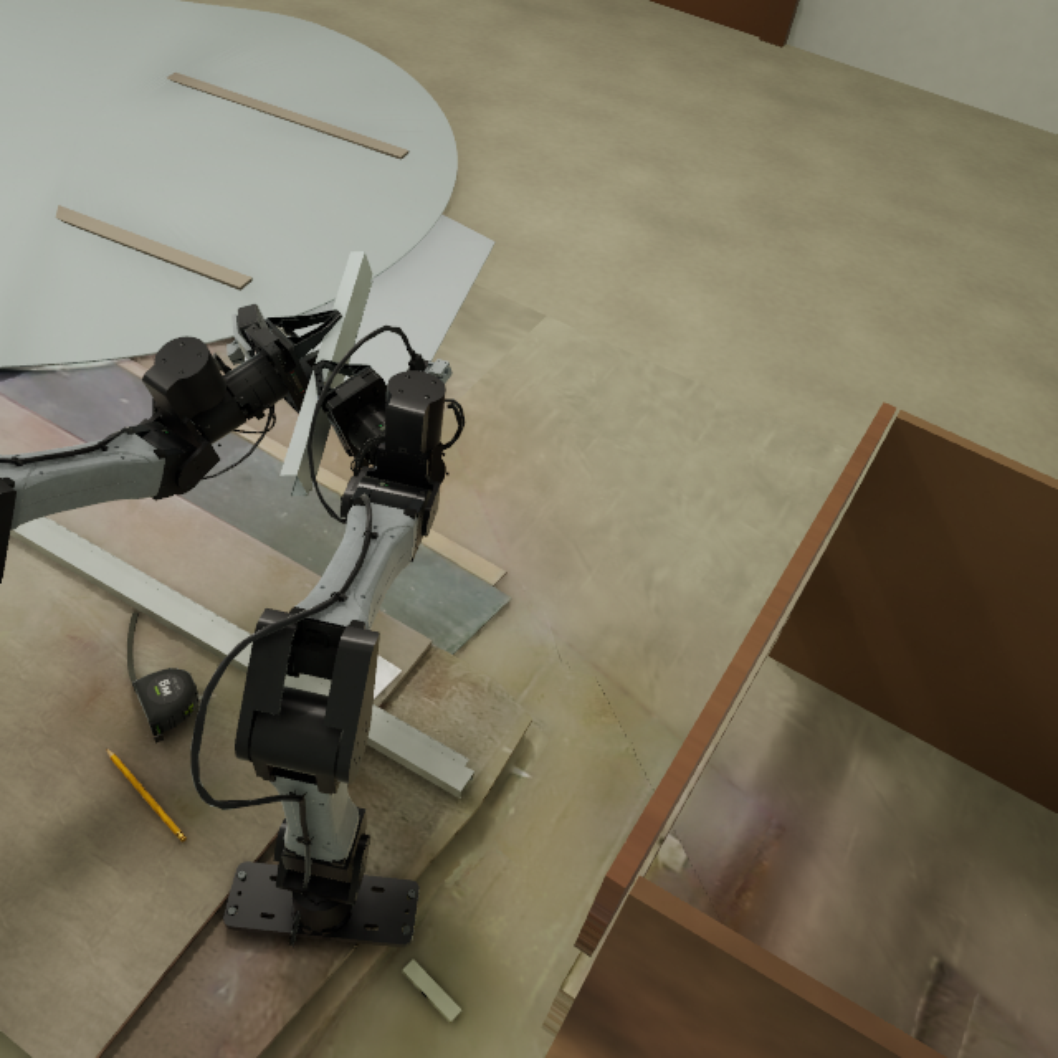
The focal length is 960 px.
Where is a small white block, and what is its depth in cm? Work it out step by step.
Location: (453, 1009)
Endpoints: (406, 966), (456, 1015)
Span in pixels = sqrt((456 - 406)^2 + (1015 - 966)^2) = 70 px
Real span ≈ 7.4 cm
Depth = focal length * real span / span in pixels = 960 * 7.4 / 70 = 101.5 cm
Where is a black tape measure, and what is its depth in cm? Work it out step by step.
Location: (176, 705)
Endpoints: (158, 671), (179, 723)
Span in pixels = sqrt((179 - 158)^2 + (723 - 671)^2) = 56 px
Real span ≈ 6.9 cm
Depth = focal length * real span / span in pixels = 960 * 6.9 / 56 = 118.3 cm
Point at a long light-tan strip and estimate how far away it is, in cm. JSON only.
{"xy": [475, 566], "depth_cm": 143.9}
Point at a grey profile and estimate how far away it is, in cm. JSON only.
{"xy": [344, 336], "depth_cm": 110.6}
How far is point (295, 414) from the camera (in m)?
1.620
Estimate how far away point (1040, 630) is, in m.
1.123
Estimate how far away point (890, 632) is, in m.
1.248
